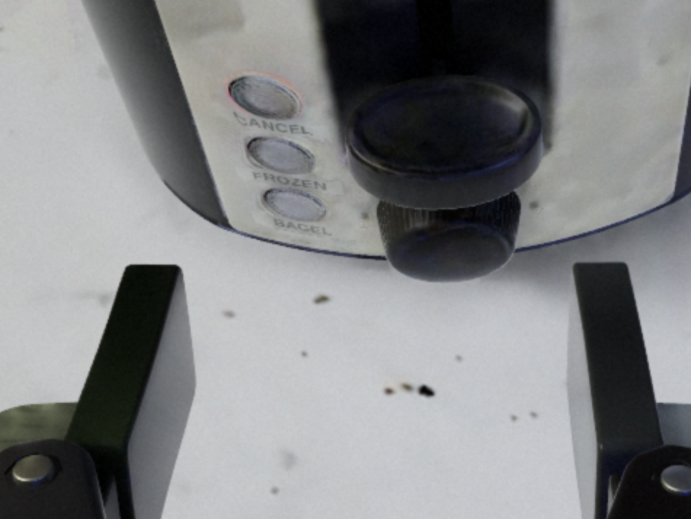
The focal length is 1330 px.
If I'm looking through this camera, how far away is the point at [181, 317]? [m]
I'd say 0.18 meters.
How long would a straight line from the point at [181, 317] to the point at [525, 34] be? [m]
Just about 0.09 meters.
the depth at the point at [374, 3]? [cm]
Approximately 23 centimeters.
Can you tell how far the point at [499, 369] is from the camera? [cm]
Close to 30 centimeters.
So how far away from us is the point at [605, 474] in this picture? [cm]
14 centimeters from the camera.
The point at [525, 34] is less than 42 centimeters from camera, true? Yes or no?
yes
